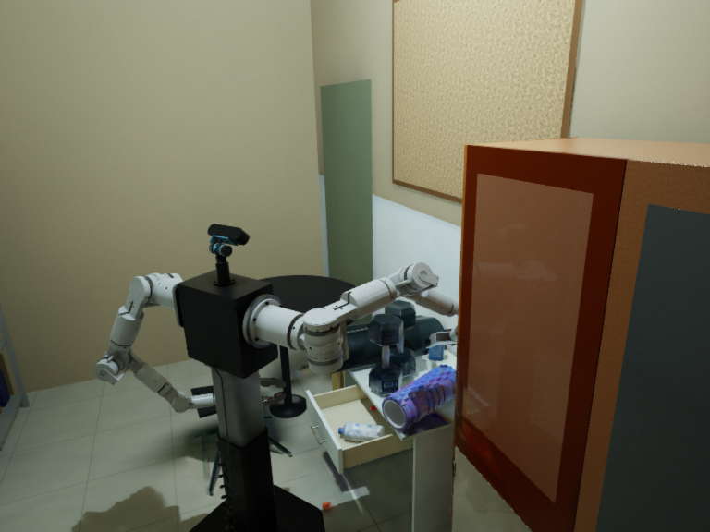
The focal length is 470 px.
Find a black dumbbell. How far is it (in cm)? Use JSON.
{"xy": [382, 379], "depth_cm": 195.3}
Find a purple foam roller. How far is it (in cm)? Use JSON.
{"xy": [434, 394], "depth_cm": 181.7}
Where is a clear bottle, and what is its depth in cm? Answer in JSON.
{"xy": [361, 435], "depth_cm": 187.3}
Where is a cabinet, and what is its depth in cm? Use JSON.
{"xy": [543, 241], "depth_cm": 105.9}
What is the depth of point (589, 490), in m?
1.04
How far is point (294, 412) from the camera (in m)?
3.15
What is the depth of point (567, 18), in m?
1.40
